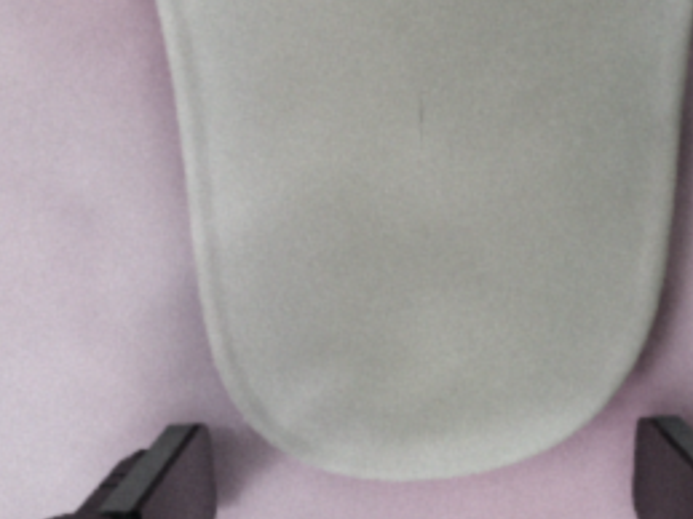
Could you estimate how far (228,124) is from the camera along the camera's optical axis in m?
0.129

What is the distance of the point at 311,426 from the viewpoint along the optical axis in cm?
13.9

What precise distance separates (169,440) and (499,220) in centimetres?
7.1

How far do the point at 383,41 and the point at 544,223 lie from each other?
0.132 feet

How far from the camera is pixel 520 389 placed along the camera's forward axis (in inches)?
5.25

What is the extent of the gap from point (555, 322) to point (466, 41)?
0.051m

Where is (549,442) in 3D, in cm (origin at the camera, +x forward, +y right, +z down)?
(13.4, 3.9, 3.5)

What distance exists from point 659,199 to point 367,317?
0.055 m

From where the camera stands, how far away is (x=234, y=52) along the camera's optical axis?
0.415 ft

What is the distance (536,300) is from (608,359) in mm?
18

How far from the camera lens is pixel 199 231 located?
0.133 m

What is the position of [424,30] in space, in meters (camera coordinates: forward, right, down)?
(0.122, 0.013, -0.037)

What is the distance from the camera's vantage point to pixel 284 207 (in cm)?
13.1

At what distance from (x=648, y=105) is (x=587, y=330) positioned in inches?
1.57

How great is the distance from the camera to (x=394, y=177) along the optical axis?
12.8cm

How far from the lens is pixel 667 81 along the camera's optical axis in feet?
0.390

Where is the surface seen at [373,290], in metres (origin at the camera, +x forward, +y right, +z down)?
(0.132, 0.005, 0.006)

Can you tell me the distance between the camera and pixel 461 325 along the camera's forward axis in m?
0.132
